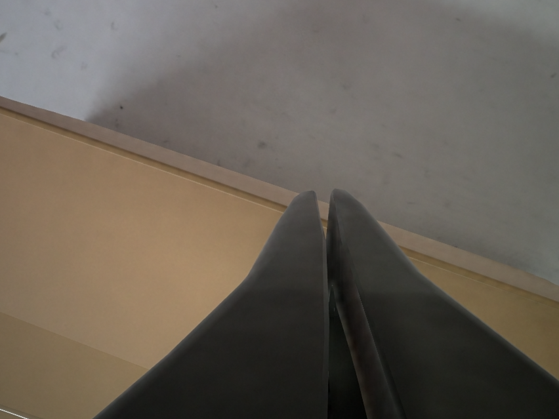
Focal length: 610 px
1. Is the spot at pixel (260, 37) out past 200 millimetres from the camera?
yes
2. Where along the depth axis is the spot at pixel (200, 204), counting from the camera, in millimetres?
137 millimetres
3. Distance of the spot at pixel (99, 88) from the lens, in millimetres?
300 millimetres
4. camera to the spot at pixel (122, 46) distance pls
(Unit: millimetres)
299 millimetres
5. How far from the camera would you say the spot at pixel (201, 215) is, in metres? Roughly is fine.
0.14 metres
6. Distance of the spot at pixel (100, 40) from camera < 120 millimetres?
no
